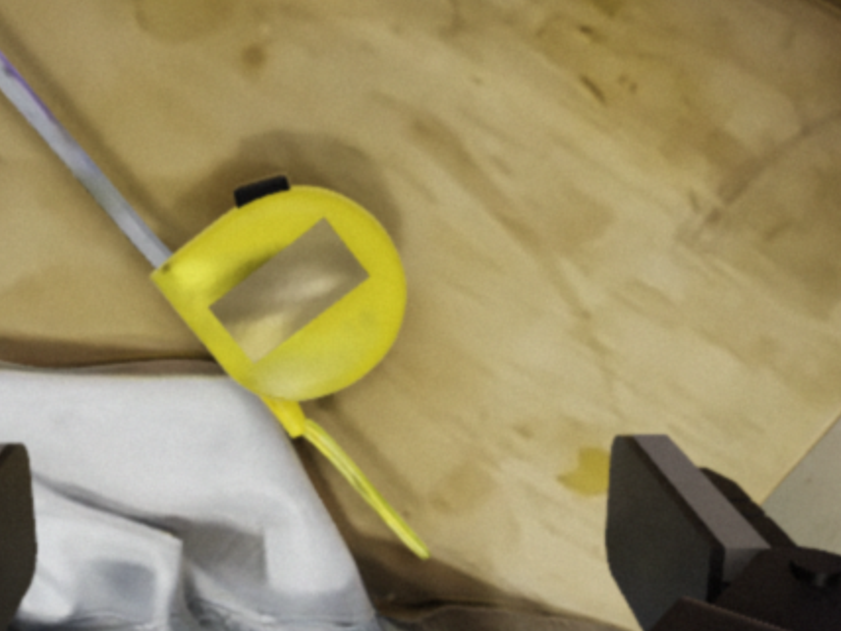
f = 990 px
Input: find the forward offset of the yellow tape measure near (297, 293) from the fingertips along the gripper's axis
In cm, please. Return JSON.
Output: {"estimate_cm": 11.9}
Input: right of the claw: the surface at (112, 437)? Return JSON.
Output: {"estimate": false}
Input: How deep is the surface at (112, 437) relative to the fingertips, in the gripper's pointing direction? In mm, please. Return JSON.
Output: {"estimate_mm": 126}
